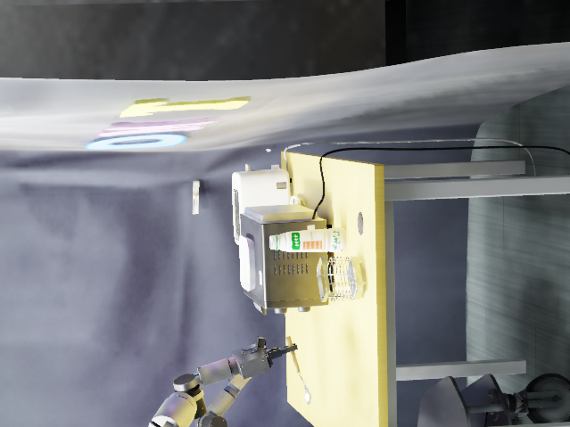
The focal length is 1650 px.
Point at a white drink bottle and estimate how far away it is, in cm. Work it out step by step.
Location: (336, 238)
Opposite edges: (269, 239), (346, 239)
Apparent size = 346 - 269 = 77 px
Actual size ≈ 20.1 cm
Depth = focal length * actual size / apparent size = 1650 * 20.1 / 77 = 430.7 cm
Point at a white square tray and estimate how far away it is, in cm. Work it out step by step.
Location: (244, 276)
Opposite edges: (246, 237), (248, 291)
Apparent size = sqrt((248 - 246)^2 + (291 - 237)^2) = 54 px
Actual size ≈ 15.4 cm
Depth = focal length * actual size / apparent size = 1650 * 15.4 / 54 = 470.6 cm
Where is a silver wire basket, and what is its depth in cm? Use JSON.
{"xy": [354, 269], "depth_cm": 417.0}
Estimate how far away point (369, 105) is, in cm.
477.6
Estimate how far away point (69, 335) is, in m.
5.596
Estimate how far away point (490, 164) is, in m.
5.112
